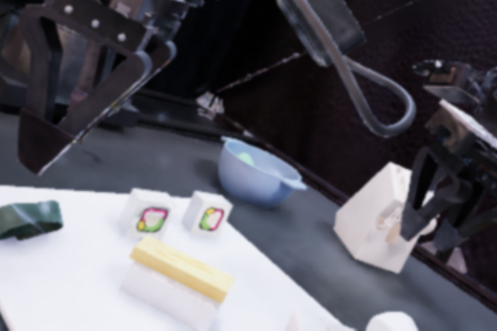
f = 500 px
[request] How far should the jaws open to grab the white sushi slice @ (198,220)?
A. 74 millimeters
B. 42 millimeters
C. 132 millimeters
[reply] B
